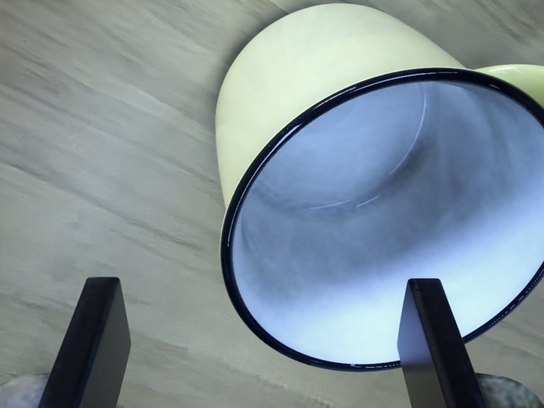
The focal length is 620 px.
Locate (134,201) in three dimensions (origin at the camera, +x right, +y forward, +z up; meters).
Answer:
(-0.054, 0.243, 0.001)

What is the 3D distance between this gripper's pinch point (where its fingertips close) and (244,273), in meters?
0.023

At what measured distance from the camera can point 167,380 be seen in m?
0.298

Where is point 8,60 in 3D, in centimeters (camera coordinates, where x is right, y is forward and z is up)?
(-8.8, 20.6, 4.8)

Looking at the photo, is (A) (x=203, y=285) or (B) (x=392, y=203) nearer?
(B) (x=392, y=203)

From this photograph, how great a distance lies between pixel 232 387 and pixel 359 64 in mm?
202

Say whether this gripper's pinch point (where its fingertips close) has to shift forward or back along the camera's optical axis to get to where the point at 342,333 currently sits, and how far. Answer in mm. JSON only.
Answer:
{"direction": "forward", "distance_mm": 46}

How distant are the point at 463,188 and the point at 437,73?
8.2 cm

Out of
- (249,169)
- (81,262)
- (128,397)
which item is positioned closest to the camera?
(249,169)

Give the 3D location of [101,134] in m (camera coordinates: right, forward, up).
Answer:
(-0.062, 0.226, 0.025)

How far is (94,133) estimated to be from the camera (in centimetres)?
22.5

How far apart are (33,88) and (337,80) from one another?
0.115 m

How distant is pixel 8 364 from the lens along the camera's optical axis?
0.907 feet

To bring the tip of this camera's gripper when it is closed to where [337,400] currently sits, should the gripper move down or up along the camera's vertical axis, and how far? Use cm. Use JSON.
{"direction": "down", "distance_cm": 8.4}

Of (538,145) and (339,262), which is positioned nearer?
(538,145)

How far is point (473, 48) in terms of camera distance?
23.3cm

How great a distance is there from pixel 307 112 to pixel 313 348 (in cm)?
7.7

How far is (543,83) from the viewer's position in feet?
0.675

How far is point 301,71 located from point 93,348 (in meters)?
0.089

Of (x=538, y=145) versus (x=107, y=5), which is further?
(x=107, y=5)

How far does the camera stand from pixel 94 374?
113 millimetres

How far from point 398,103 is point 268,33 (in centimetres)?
5.8

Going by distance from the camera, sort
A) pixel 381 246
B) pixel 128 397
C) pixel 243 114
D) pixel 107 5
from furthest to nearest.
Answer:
pixel 128 397, pixel 381 246, pixel 107 5, pixel 243 114

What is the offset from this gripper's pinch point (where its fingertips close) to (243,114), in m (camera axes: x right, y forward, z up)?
(-0.007, 0.031, 0.046)

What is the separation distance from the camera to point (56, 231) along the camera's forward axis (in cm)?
24.4

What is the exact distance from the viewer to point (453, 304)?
7.62 inches

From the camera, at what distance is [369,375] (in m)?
0.322
